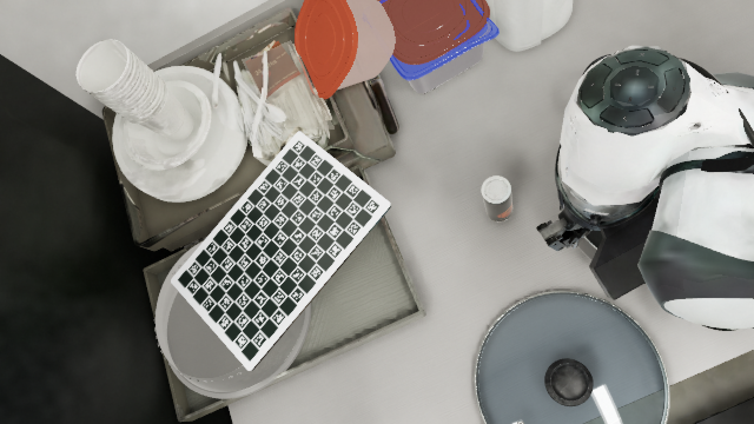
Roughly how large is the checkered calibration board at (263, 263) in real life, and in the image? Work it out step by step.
True span ≈ 30.1 cm
Endpoints: (210, 327), (345, 167)
Span in the image = √((345 - 210)² + (327 - 167)²) = 209 px
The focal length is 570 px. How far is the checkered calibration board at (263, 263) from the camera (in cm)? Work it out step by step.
Depth = focal length × true span / span in the image = 570 × 30.1 / 209 = 82.1 cm
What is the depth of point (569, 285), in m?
0.813
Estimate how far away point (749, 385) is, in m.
1.503
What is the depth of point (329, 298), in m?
0.891
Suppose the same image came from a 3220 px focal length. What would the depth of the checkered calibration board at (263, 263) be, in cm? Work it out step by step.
Depth = focal length × true span / span in the image = 3220 × 30.1 / 209 = 463.7 cm
